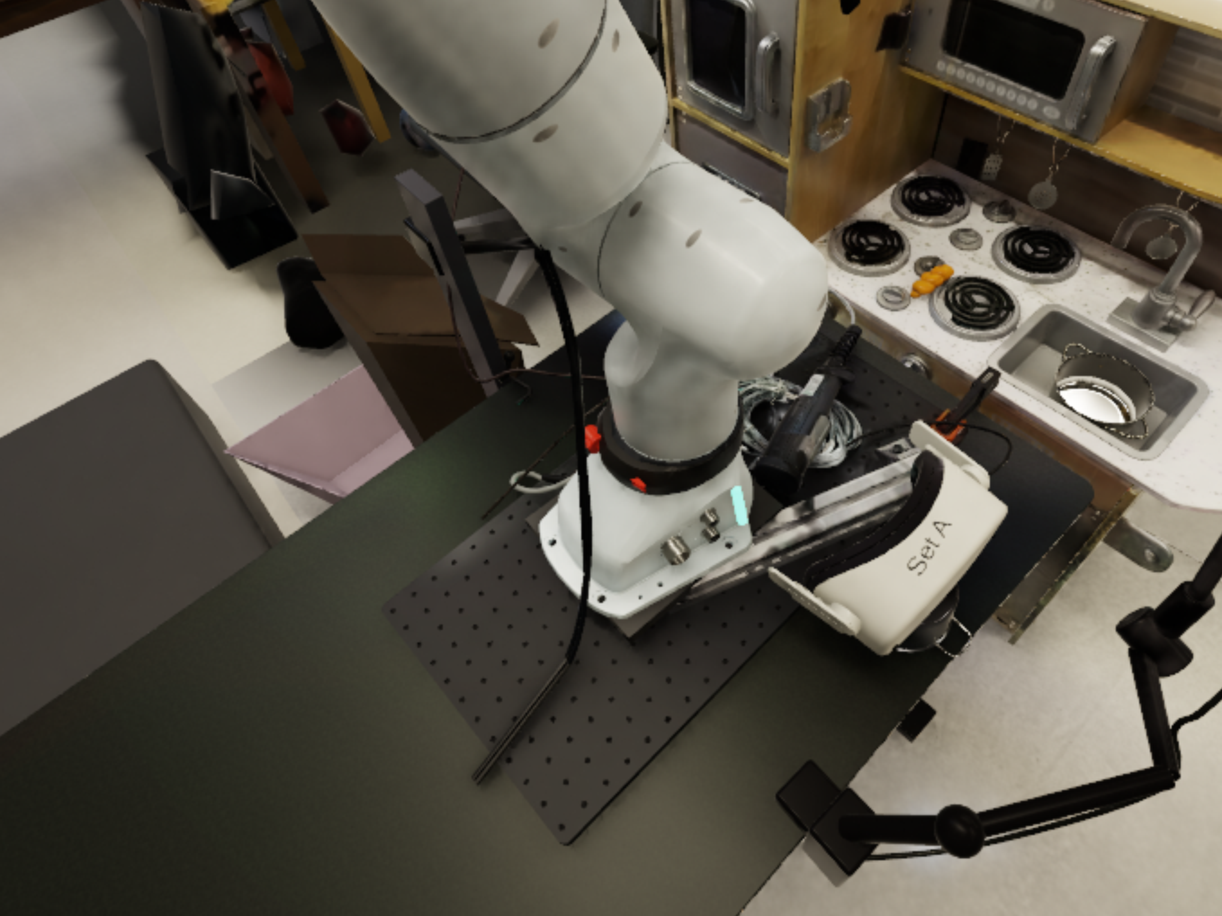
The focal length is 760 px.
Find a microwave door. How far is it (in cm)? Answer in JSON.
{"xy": [1089, 53], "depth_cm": 91.9}
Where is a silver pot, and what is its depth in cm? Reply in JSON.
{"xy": [1075, 387], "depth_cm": 115.9}
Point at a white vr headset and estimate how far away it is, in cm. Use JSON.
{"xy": [889, 558], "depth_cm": 62.6}
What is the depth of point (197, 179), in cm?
197.8
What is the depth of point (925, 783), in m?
1.305
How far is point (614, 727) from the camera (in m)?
0.699
